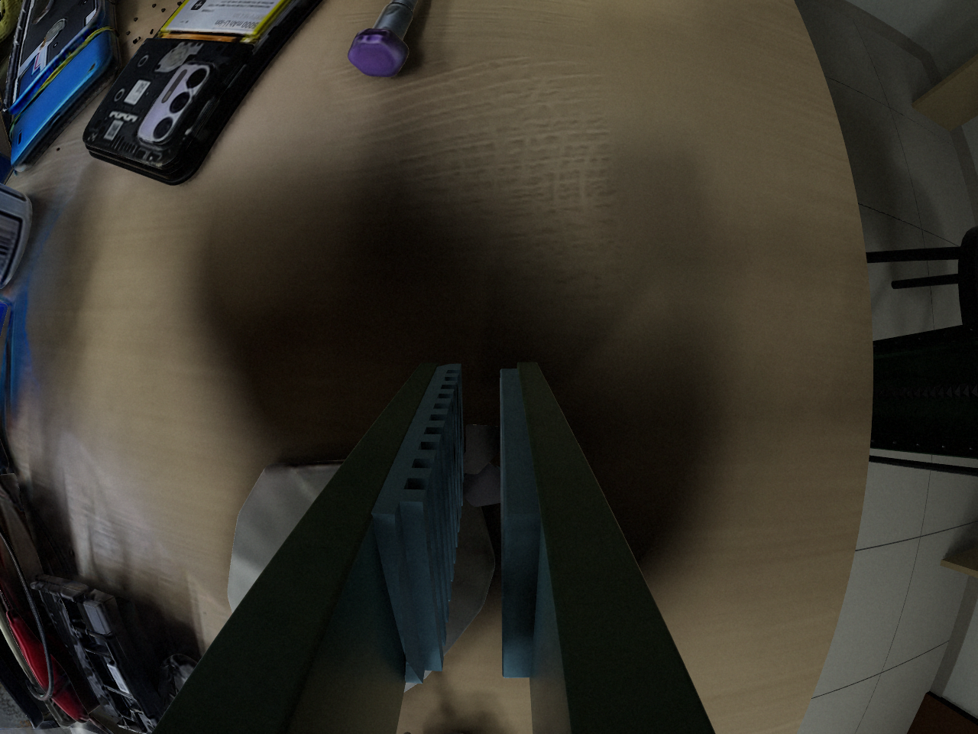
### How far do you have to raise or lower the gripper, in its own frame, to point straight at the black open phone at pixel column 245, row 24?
The up/down move of the end effector in its own frame that lines it up with the black open phone at pixel column 245, row 24 is 4.7 inches up.

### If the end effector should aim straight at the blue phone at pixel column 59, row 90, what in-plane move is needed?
The offset is 7.8 inches to the left and 5.0 inches up.

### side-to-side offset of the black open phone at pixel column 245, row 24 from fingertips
3.4 inches to the left, roughly.

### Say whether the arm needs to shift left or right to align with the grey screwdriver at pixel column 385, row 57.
My answer: left.

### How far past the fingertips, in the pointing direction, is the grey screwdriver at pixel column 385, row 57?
2.0 inches forward.

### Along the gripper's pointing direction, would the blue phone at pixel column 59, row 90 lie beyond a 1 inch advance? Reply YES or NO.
YES

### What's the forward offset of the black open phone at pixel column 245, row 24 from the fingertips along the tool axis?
Approx. 2.5 inches.

